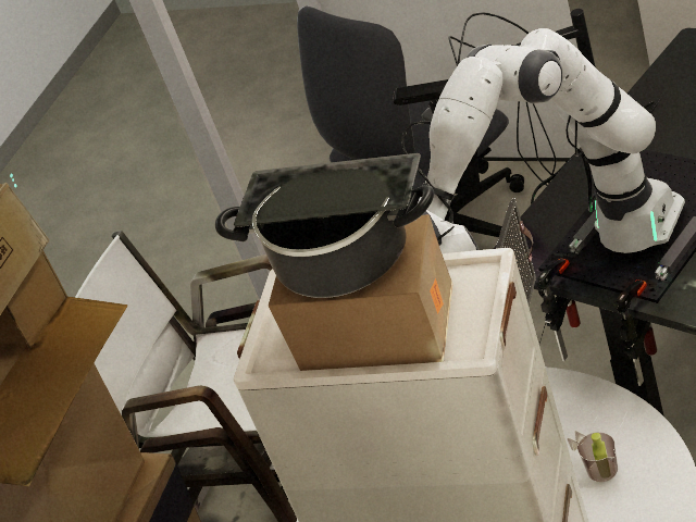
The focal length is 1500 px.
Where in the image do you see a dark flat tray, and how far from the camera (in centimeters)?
[328, 190], 247.8 centimeters

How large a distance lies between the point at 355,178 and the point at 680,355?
2.290m

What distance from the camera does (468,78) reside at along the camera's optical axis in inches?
113.50

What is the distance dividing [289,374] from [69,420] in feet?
3.379

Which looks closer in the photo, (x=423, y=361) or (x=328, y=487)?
(x=423, y=361)

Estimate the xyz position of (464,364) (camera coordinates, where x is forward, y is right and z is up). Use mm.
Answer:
(2463, 192, -171)

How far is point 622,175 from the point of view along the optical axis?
128.23 inches

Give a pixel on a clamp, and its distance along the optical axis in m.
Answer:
(639,338), 3.356 m

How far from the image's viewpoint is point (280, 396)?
259.3 cm

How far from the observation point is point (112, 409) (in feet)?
11.672

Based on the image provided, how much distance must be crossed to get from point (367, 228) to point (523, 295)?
1.473 feet

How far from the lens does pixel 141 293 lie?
13.823 ft

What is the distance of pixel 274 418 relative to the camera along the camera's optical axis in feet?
8.644

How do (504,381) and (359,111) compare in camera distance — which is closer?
(504,381)

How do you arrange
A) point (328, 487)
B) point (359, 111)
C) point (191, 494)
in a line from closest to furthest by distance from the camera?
point (328, 487) < point (191, 494) < point (359, 111)

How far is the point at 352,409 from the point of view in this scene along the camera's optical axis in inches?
101.52

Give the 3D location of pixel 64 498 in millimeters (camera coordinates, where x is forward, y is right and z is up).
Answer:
(3423, -648, -543)

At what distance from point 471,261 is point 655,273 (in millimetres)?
797

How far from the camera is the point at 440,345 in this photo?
2.490 m
